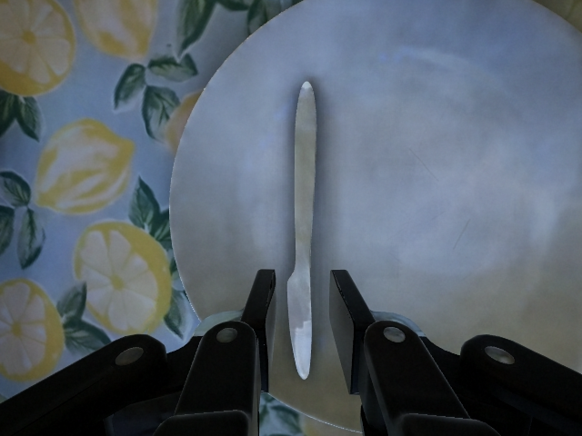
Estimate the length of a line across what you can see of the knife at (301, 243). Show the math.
Actual size ≈ 15.2 cm
Opposite edges: (298, 372), (305, 81)
Size in pixels = √((305 - 298)² + (372 - 81)²) = 291 px
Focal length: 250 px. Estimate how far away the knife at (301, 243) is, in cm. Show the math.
Depth = focal length × actual size / size in pixels = 250 × 15.2 / 291 = 13.1 cm
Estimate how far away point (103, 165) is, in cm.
17.1
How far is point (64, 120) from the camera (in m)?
0.174
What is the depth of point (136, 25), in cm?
16.4
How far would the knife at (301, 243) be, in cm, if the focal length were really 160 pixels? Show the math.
Depth = focal length × actual size / size in pixels = 160 × 15.2 / 291 = 8.4 cm
